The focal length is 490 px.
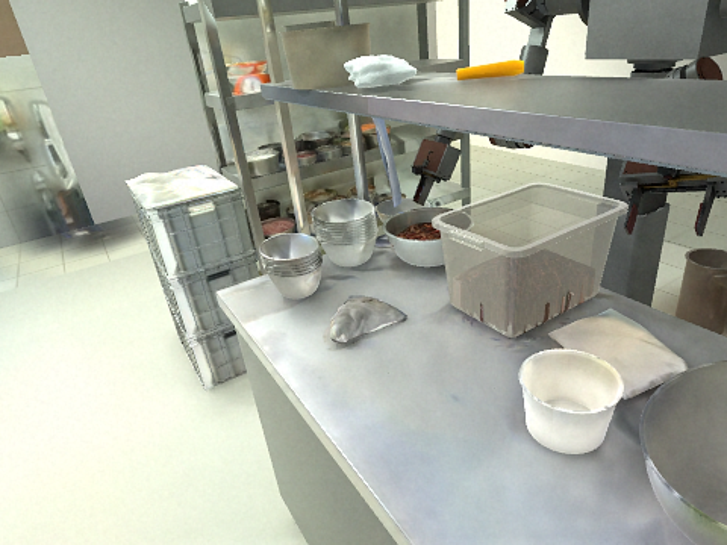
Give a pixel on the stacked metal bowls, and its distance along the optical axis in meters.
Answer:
(274, 250), 1.211 meters

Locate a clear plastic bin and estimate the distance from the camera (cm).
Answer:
(532,236), 115.2 cm

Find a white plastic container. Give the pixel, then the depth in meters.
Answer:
(570, 395), 0.771 meters

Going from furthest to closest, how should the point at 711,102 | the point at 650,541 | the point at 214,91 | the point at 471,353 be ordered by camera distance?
1. the point at 214,91
2. the point at 471,353
3. the point at 650,541
4. the point at 711,102

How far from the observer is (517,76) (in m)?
0.790

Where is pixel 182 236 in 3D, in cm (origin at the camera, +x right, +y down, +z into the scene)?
(-71.4, -13.9, 193.5)

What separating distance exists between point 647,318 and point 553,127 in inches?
25.27

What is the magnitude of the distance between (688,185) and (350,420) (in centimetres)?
63.1

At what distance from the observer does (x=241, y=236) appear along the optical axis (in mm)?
2059

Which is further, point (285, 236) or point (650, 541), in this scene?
point (285, 236)

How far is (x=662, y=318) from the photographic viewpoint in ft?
3.099

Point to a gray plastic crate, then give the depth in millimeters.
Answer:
(220,221), 1990 millimeters

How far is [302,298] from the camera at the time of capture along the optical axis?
1.174m

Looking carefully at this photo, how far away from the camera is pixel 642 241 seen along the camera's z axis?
1315mm

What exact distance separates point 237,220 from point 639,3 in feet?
5.028

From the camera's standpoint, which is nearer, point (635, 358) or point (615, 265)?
point (635, 358)

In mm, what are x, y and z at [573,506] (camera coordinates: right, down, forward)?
(267, 298, 613)

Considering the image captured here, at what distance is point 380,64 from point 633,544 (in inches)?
29.29

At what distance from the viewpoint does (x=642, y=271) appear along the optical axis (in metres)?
1.372

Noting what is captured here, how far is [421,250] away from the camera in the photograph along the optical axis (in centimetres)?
119.1

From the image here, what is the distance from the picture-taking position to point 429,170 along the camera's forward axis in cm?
128.7
